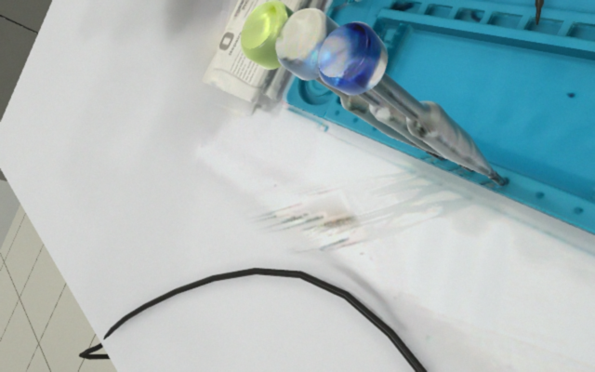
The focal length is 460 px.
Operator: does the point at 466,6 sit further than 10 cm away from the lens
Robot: yes
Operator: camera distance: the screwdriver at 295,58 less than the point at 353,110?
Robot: yes
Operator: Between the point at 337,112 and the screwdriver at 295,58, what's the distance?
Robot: 15.3 cm
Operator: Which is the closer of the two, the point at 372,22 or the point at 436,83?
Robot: the point at 436,83
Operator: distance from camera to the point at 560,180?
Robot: 19.0 cm
